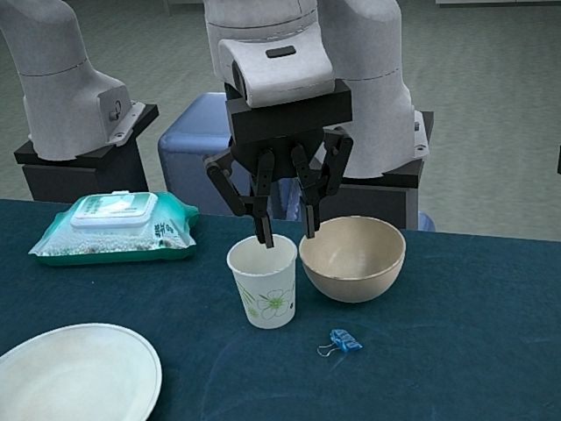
- Depth estimate for the beige bowl at <364, 260>, please. Round it.
- 77 cm.
- Answer this for the image: the spot at pixel <389, 11> closer to the camera than the spot at pixel <275, 362>? (Y/N)
- N.
- What's the distance from my viewpoint to the blue binder clip at <347, 342>? Round it.
- 66 cm.
- Can you tell how far the paper cup at <248, 258> is from the camera? Round it.
- 72 cm.
- Which one is closer to the lens, the spot at pixel <216, 131> or the spot at pixel <210, 366>, in this image?
- The spot at pixel <210, 366>.
- How far away from the viewer does the spot at pixel <58, 72> sit? Round it.
- 101 cm.
- Depth of the spot at pixel <47, 352> from the viewer? Round it.
- 69 cm.
- Along the viewing direction, how far away is the spot at pixel <360, 151>? Round it.
- 90 cm.
